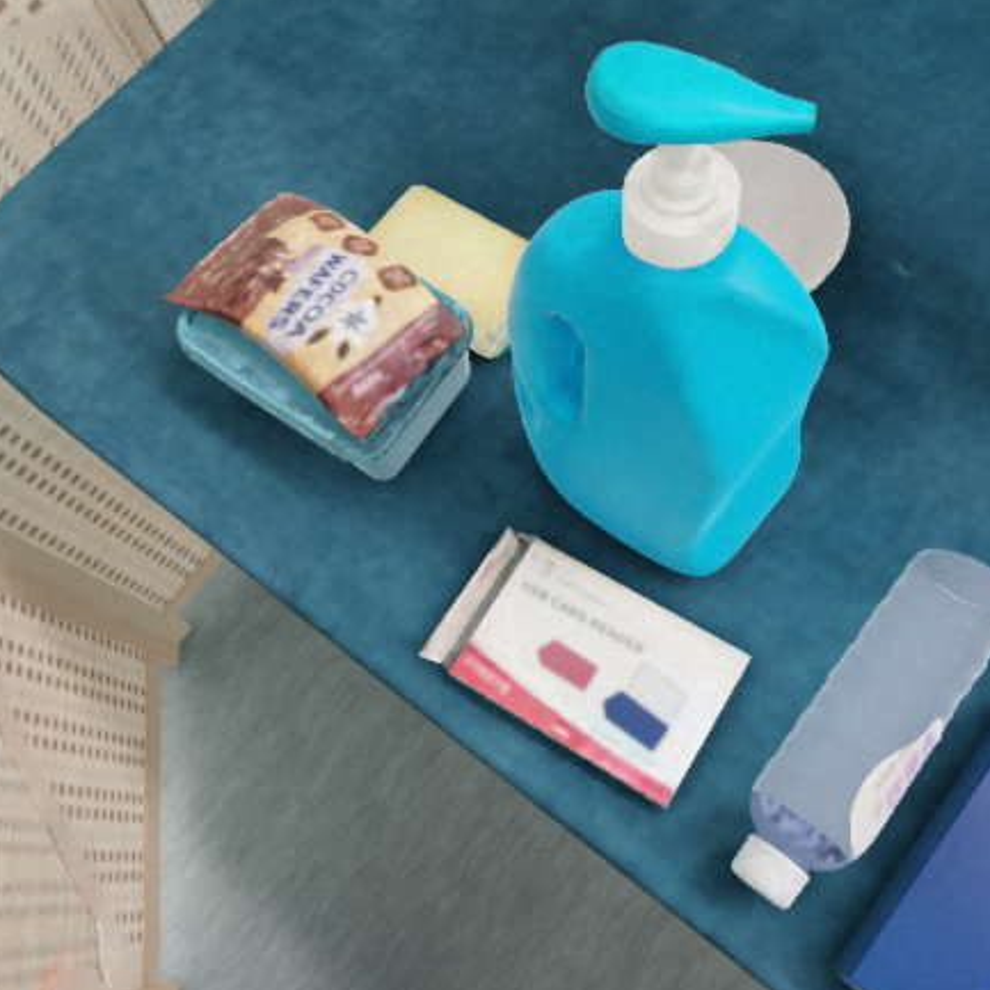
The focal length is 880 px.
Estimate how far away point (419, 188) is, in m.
0.56
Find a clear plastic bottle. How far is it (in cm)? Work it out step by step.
Location: (824, 783)
Endpoints: (784, 855), (984, 564)
Size in the image = √((984 − 784)² + (855 − 564)²) = 353 px
Physical size ≈ 16.5 cm
Distance from the camera = focal length × physical size ÷ size in the image = 880 × 16.5 ÷ 353 = 41.1 cm
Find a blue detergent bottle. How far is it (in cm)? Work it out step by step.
Location: (684, 453)
Endpoints: (507, 342), (799, 422)
Size in the image = √((799 − 507)² + (422 − 342)²) = 303 px
Physical size ≈ 13.1 cm
Distance from the camera = focal length × physical size ÷ size in the image = 880 × 13.1 ÷ 303 = 38.0 cm
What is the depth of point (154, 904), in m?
1.14
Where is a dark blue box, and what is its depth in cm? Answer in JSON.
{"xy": [975, 890], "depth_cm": 38.6}
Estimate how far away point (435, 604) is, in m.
0.50
